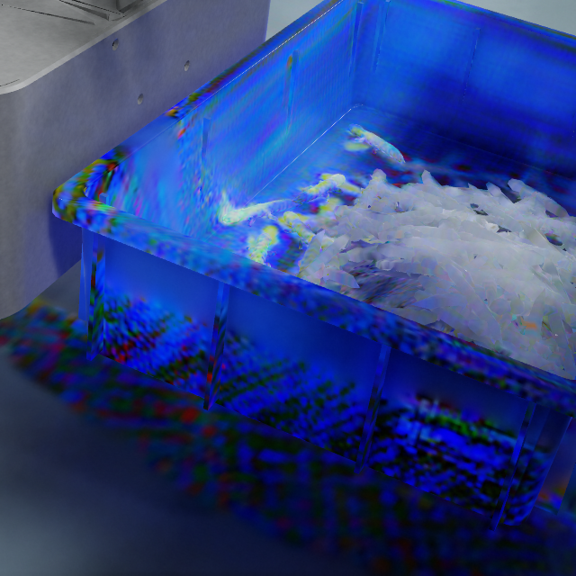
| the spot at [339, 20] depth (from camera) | 4.3 feet |
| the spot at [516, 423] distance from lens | 2.8 feet |
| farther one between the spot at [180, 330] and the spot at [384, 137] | The spot at [384, 137] |
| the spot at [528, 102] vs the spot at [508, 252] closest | The spot at [508, 252] |
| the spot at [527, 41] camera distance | 4.4 feet |
